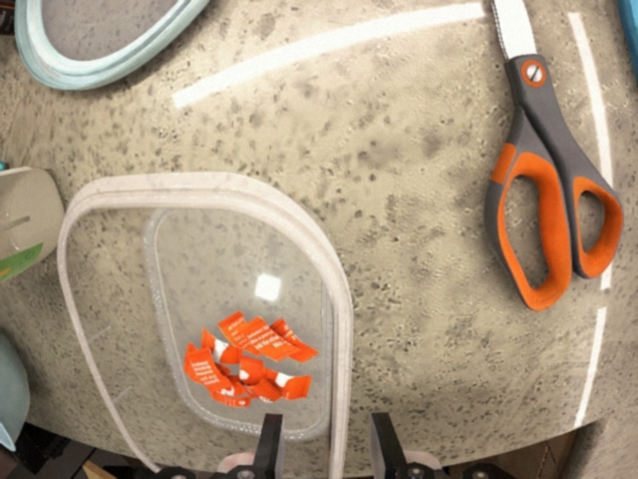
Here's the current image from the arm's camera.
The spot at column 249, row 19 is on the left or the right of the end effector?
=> Left.
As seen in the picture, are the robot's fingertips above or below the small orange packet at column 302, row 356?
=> Below.
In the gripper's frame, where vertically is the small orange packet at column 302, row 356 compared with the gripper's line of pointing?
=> Up: 17mm.
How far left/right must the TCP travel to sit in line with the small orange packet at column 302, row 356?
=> Left: 13mm.
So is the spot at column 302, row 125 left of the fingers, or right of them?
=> Left.
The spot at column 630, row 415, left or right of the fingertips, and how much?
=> Right: 259mm.
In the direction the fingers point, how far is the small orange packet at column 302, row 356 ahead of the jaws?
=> 48mm.
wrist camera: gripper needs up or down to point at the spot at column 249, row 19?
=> Up.
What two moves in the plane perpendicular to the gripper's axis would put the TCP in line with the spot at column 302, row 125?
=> Left: 11mm, then up: 130mm.
